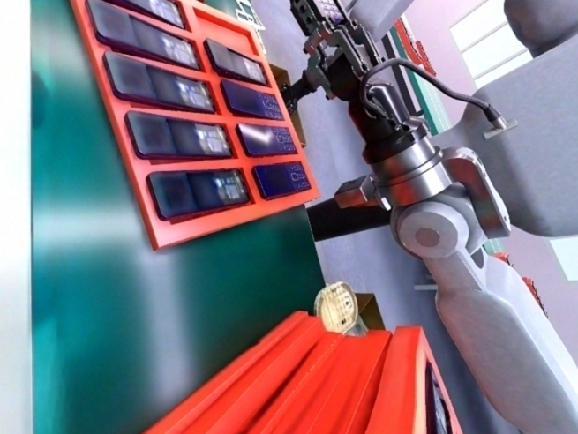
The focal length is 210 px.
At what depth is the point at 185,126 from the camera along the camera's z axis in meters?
0.261

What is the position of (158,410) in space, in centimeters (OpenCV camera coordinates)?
(-12.5, 18.1, 20.3)

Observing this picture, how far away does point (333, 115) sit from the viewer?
221.8 centimetres

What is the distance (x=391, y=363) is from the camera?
0.711 feet

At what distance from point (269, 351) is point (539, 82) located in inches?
21.70

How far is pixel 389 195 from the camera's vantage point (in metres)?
0.247

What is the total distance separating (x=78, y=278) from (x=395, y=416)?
280 mm

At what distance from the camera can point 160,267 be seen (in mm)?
231

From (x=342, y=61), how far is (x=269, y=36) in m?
2.186

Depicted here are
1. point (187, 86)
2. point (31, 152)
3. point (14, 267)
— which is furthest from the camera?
point (187, 86)

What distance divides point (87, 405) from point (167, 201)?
0.592 ft

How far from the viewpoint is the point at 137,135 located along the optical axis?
0.684 ft

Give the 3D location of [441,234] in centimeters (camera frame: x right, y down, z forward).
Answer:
(15.3, 1.5, 22.9)

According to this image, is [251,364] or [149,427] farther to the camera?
[251,364]

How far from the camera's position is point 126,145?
0.699 ft

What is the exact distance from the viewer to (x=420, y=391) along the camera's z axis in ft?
0.624

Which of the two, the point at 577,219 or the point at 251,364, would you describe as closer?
the point at 251,364
